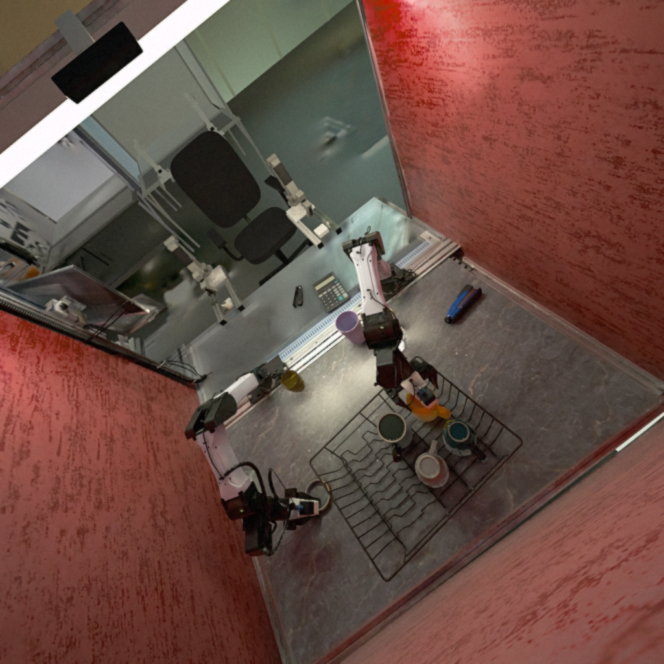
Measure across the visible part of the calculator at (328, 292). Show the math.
Physical size ≈ 11.4 cm
Edge pixels: (319, 299), (341, 284)
Apparent size = √((341 - 319)² + (299 - 284)²) = 27 px
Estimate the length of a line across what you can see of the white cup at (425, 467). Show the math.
Physical size ≈ 7.7 cm
Edge pixels: (415, 471), (444, 460)
Apparent size = √((444 - 415)² + (471 - 460)²) = 31 px
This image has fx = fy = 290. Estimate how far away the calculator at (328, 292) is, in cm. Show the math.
Distance from the camera = focal length × physical size / apparent size = 290 × 11.4 / 27 = 122.4 cm
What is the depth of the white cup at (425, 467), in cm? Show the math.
Distance from the camera = focal length × physical size / apparent size = 290 × 7.7 / 31 = 72.0 cm
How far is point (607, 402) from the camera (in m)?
0.74
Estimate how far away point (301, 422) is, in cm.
104.6
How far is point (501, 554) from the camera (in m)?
0.50
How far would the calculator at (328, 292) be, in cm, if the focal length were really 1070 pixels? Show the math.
Distance from the camera = focal length × physical size / apparent size = 1070 × 11.4 / 27 = 451.8 cm
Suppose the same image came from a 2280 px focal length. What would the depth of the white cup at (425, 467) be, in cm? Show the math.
Distance from the camera = focal length × physical size / apparent size = 2280 × 7.7 / 31 = 566.3 cm
